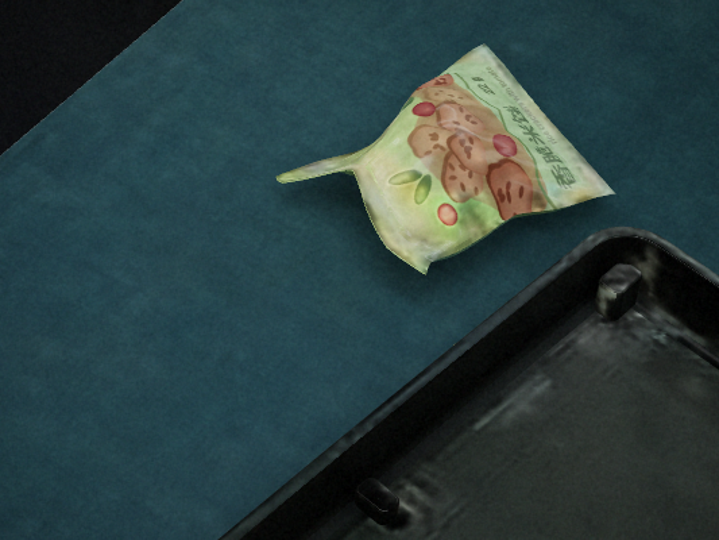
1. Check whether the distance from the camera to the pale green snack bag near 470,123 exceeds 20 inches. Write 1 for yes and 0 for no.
1
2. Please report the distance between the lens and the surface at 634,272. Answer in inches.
30.6 inches
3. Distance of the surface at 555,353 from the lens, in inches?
30.4 inches
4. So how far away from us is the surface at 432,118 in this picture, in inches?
31.3 inches
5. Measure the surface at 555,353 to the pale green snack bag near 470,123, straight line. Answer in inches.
3.8 inches
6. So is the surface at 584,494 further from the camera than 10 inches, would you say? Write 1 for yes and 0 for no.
1
